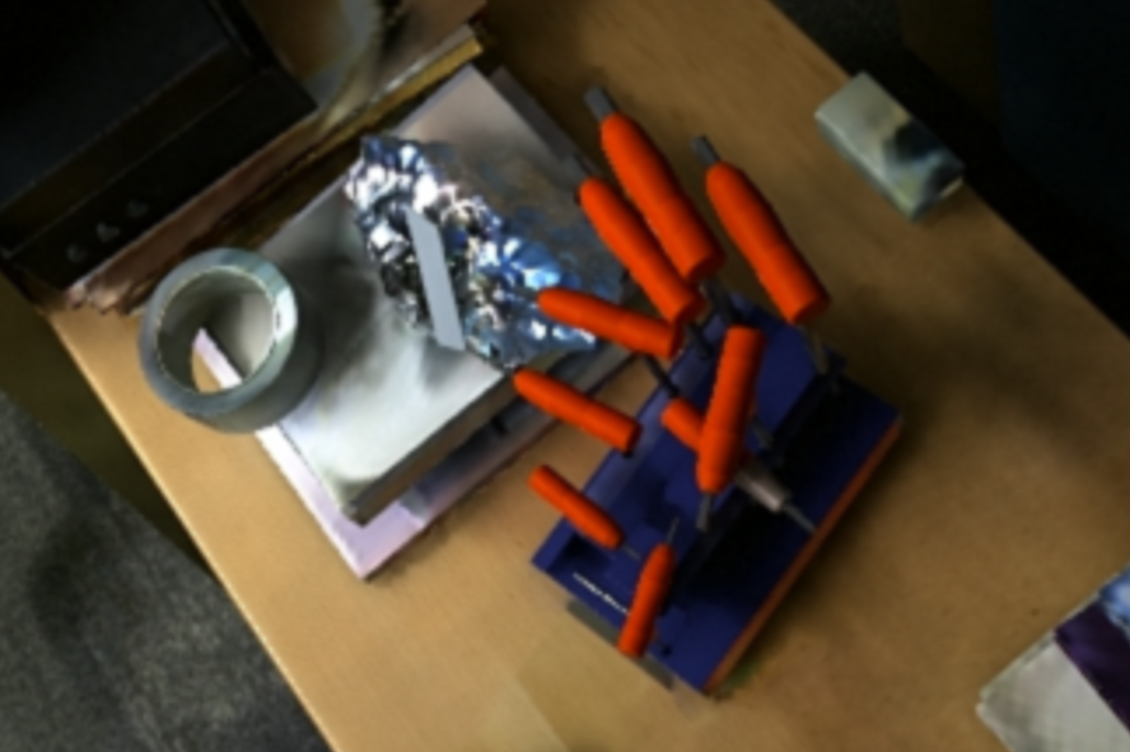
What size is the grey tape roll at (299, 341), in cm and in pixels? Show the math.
Physical size ≈ 11.2 cm
Edge pixels: (155, 290), (307, 391)
Apparent size = √((307 − 155)² + (391 − 290)²) = 182 px
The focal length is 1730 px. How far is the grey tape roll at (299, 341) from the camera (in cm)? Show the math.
Depth = focal length × physical size ÷ apparent size = 1730 × 11.2 ÷ 182 = 106.5 cm
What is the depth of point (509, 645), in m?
1.03
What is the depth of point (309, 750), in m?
2.04
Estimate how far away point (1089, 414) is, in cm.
95.7
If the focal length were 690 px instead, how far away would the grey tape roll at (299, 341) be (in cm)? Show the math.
Depth = focal length × physical size ÷ apparent size = 690 × 11.2 ÷ 182 = 42.5 cm
